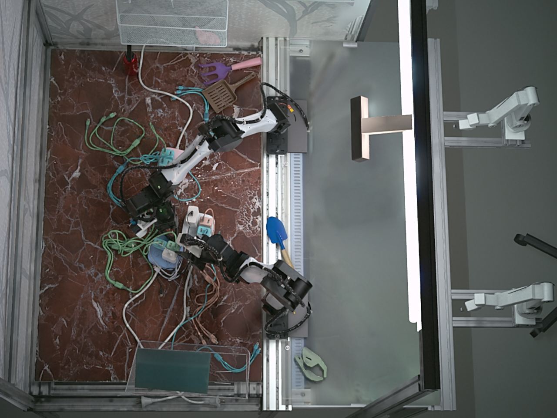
Q: dist the red spray bottle at (130, 66) to the surface at (186, 63)?
a) 0.21 metres
b) 0.14 metres
A: a) 0.21 metres
Q: Who's closer to the camera, the dark teal rectangular panel at (151, 365) or the red spray bottle at (130, 66)?
a) the red spray bottle
b) the dark teal rectangular panel
A: b) the dark teal rectangular panel
Q: How far is the surface at (199, 171) to the green charging cable at (121, 286)?
a) 0.46 metres
b) 0.25 metres
A: a) 0.46 metres
Q: The peach charging cable at (214, 341) — depth?
a) 7.12 metres
b) 1.80 metres
c) 3.58 metres
d) 0.91 metres
A: c) 3.58 metres
Q: Tell me the distance from the viewpoint to the green charging cable at (121, 286).
a) 0.94 metres
b) 1.84 metres
c) 3.60 metres
d) 7.03 metres
A: c) 3.60 metres
Q: Say the depth of the surface at (85, 151).
a) 7.32 metres
b) 3.71 metres
A: b) 3.71 metres
Q: Next, the distance between the peach charging cable at (214, 341) and the dark teal rectangular panel at (151, 365).
a) 0.41 metres
b) 0.25 metres
A: a) 0.41 metres
Q: If I drew a straight line from the surface at (67, 139) to the surface at (92, 225), how long would it be?
a) 0.64 metres
b) 0.30 metres
c) 0.44 metres
A: b) 0.30 metres
